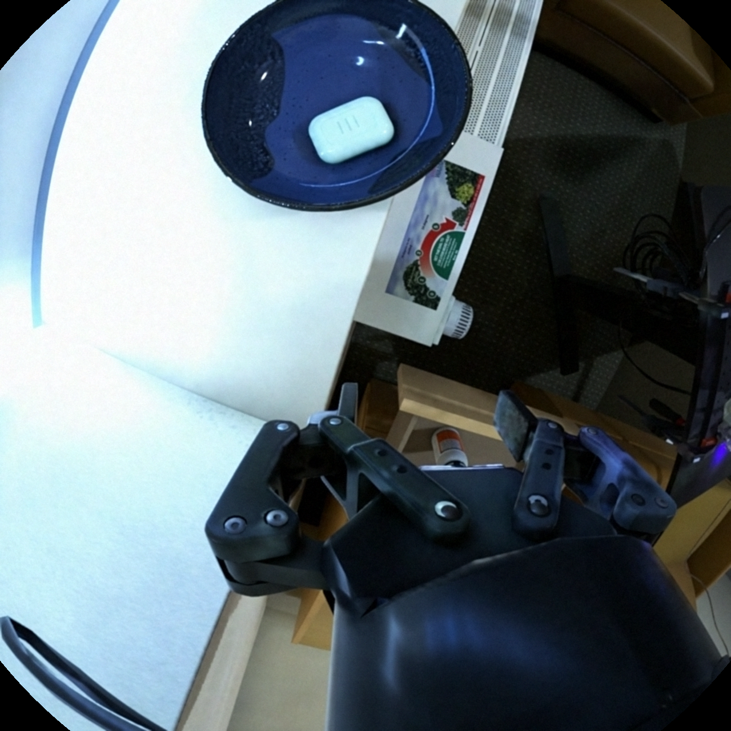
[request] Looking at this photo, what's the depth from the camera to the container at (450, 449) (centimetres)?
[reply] 48.9 centimetres
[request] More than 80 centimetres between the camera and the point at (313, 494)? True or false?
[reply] True
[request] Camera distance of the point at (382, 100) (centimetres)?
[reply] 19.4 centimetres
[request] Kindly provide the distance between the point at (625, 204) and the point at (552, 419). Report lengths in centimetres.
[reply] 97.1 centimetres
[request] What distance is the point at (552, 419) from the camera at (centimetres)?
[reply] 53.3 centimetres
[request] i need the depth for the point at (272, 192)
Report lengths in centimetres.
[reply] 19.7 centimetres
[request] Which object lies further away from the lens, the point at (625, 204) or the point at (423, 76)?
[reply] The point at (625, 204)
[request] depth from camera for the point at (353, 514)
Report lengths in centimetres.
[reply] 10.1 centimetres
